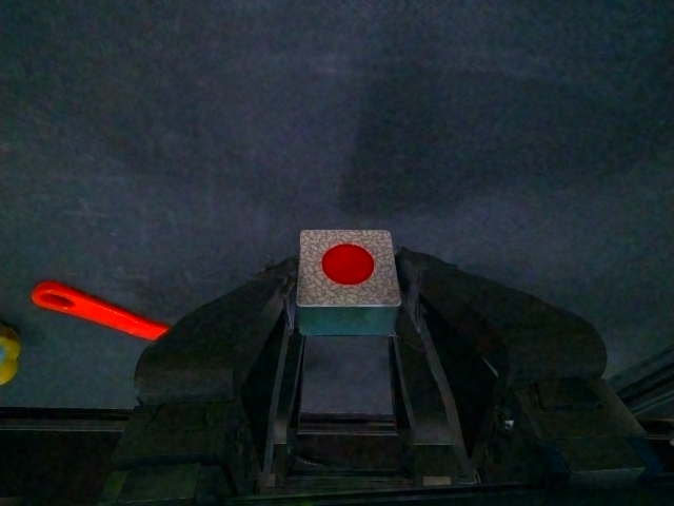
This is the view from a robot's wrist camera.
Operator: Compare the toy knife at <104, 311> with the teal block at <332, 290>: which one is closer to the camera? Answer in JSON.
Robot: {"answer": "teal block"}
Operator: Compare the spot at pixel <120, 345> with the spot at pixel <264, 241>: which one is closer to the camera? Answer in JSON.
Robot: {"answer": "spot at pixel <264, 241>"}
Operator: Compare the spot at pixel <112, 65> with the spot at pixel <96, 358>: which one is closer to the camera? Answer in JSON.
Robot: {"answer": "spot at pixel <112, 65>"}
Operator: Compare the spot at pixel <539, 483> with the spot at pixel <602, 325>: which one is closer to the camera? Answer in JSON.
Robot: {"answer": "spot at pixel <539, 483>"}
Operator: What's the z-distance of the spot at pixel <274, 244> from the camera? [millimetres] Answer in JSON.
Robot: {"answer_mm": 197}
